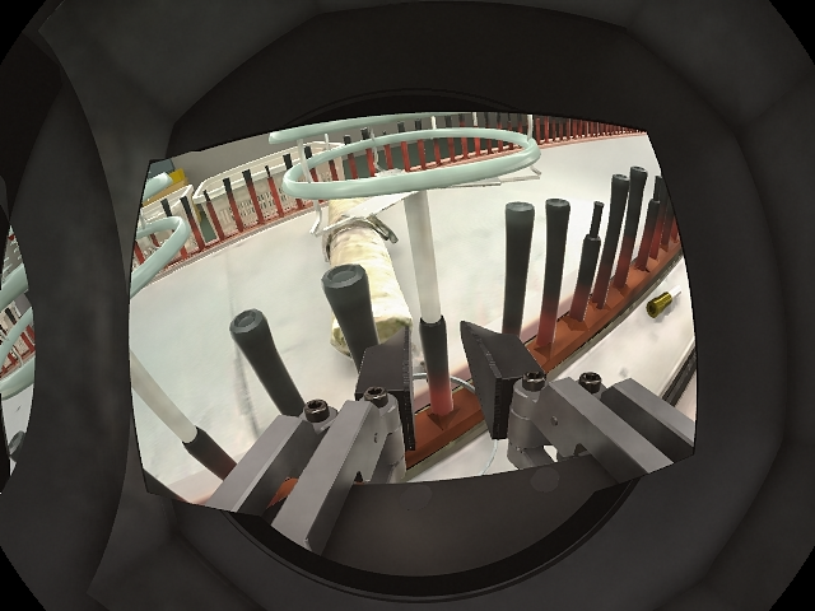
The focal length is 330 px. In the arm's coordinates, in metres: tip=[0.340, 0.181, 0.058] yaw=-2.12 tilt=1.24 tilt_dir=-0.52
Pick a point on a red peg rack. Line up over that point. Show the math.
Red peg rack: pixel (558, 210)
Going straight down, the gripper lands at: (451, 474)
Offset right in the picture ~ 0.094 m
Offset up in the picture ~ 0.089 m
Picture right, in the arm's axes = (cos(yaw), sin(yaw)) = (cos(-2.12), sin(-2.12)) = (-0.522, -0.853)
Picture up, in the arm's axes = (-sin(yaw), cos(yaw)) = (0.853, -0.522)
Move = offset right * picture right + offset up * picture up = 0.094 * (-0.522, -0.853) + 0.089 * (0.853, -0.522) = (0.027, -0.127) m
Target = tip + move = (0.340, 0.181) + (0.027, -0.127) = (0.367, 0.054) m
Length of the move = sqrt(0.027**2 + (-0.127)**2) = 0.130 m
Lined up before moving (within 0.02 m)? 0.130 >= 0.02, so no
